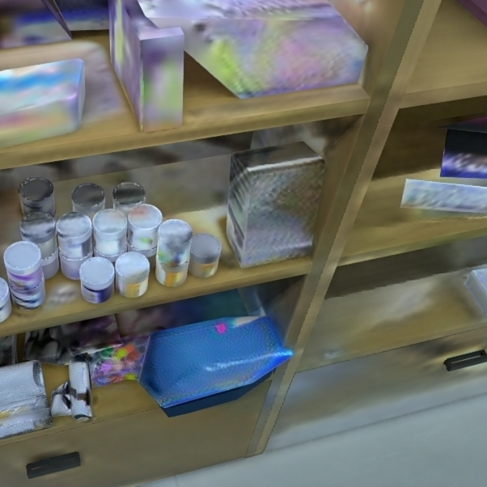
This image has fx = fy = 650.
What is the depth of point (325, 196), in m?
1.00
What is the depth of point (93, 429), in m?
1.30
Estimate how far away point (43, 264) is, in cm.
100.4
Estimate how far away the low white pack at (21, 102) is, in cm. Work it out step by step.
Physical span ≈ 8.9 cm
Edges: (13, 68), (30, 141)
Apparent span = √((30 − 13)² + (141 − 68)²) = 75 px
Depth = focal length × physical span / apparent span = 650 × 8.9 / 75 = 77.1 cm
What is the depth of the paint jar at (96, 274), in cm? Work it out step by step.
Physical span ≈ 7.1 cm
Edges: (96, 257), (96, 303)
Apparent span = 303 − 257 = 46 px
Depth = focal length × physical span / apparent span = 650 × 7.1 / 46 = 100.3 cm
